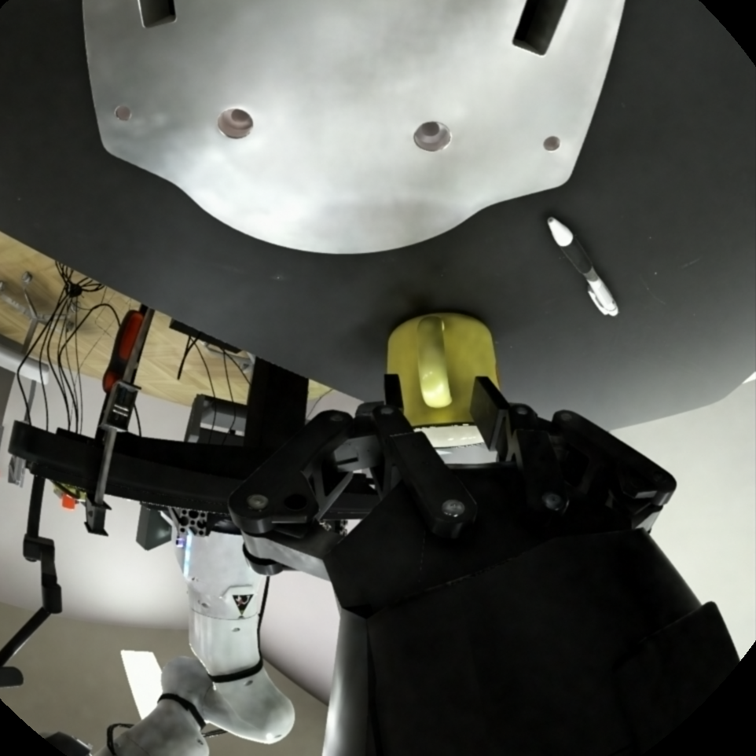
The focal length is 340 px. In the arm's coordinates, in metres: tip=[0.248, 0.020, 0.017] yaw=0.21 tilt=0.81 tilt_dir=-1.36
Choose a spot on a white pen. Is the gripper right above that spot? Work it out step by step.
White pen: pixel (584, 267)
Where the gripper would land: (426, 270)
Offset right in the picture ≈ 0.094 m
Offset up in the picture ≈ 0.029 m
Picture right, in the arm's axes = (cos(yaw), sin(yaw)) = (cos(0.21), sin(0.21)) = (0.978, 0.208)
Picture up, in the arm's axes = (-sin(yaw), cos(yaw)) = (-0.208, 0.978)
Move = offset right * picture right + offset up * picture up = 0.094 * (0.978, 0.208) + 0.029 * (-0.208, 0.978) = (0.086, 0.048) m
New position = tip + move = (0.248, 0.020) + (0.086, 0.048) = (0.334, 0.068) m
Length of the move = sqrt(0.086^2 + 0.048^2) = 0.098 m
Lined up (within 0.02 m)? 0.098 >= 0.02, so no
